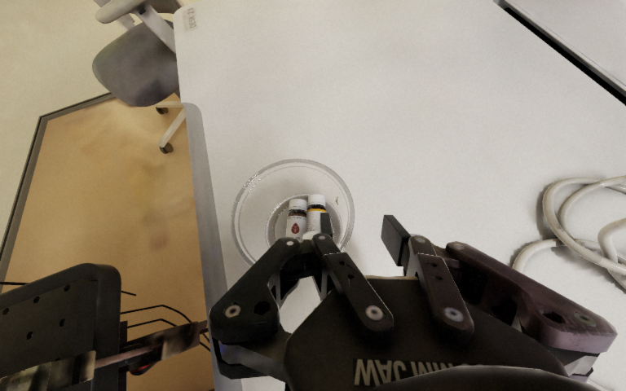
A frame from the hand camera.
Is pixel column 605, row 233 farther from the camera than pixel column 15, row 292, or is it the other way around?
pixel column 15, row 292

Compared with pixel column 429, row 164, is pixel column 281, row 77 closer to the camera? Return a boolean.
False

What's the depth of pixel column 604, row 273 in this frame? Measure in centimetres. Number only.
21.2

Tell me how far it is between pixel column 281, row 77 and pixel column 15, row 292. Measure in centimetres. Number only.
43.2

